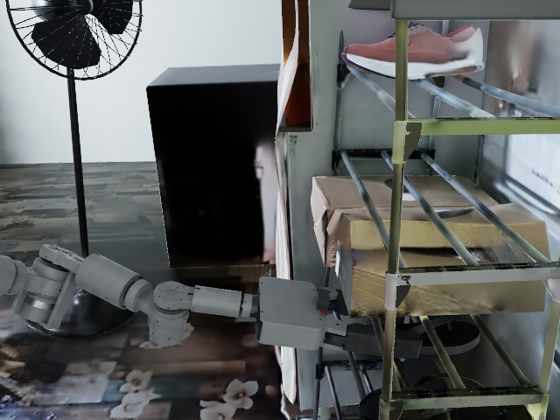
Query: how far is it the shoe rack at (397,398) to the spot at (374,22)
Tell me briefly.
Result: Looks like 0.702 metres.
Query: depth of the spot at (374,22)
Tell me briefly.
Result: Roughly 1.069 metres.
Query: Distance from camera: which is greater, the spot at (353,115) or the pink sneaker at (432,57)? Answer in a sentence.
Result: My answer is the spot at (353,115).
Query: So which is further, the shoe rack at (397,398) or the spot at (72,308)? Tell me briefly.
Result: The spot at (72,308).
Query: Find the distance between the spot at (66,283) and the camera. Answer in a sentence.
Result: It's about 1.114 metres away.
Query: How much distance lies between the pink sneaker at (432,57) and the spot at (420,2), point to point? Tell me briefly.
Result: Approximately 0.364 metres.
